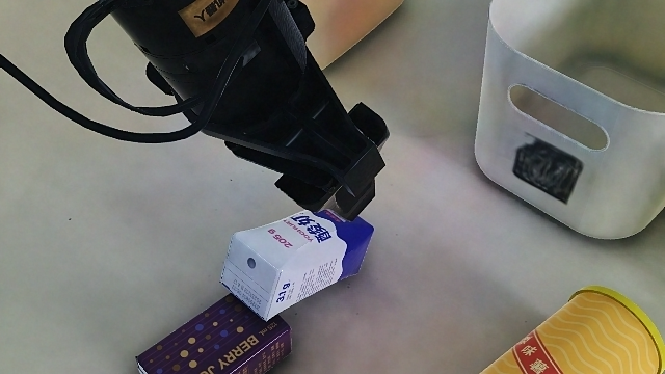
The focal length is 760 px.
### How far is the point at x=423, y=111 from where the picture was taken?
A) 27 inches
B) 109 inches
C) 54 inches
A)

### Tell me which of the point at x=530, y=138 and the point at x=652, y=18 sits nearer to the lens.
A) the point at x=530, y=138
B) the point at x=652, y=18
A)

### What's the camera's distance to the point at x=281, y=95?
A) 9 inches
B) 13 inches
B)

